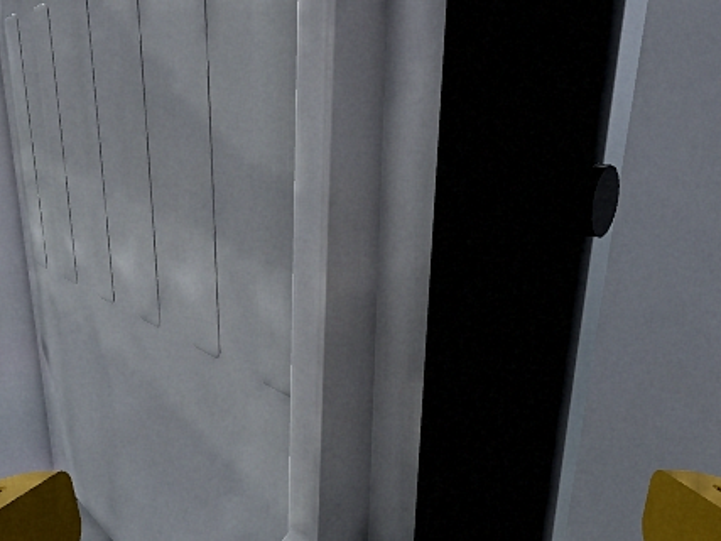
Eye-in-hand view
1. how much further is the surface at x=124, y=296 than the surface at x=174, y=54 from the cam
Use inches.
About 2.7 in further away.
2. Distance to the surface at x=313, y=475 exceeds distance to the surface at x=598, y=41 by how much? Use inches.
Around 1.5 in, I think.
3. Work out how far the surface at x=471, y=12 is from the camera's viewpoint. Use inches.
It's 4.3 in away.
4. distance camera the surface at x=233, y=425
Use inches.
Depth: 8.4 in.
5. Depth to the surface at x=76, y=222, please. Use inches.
I'd say 11.4 in.
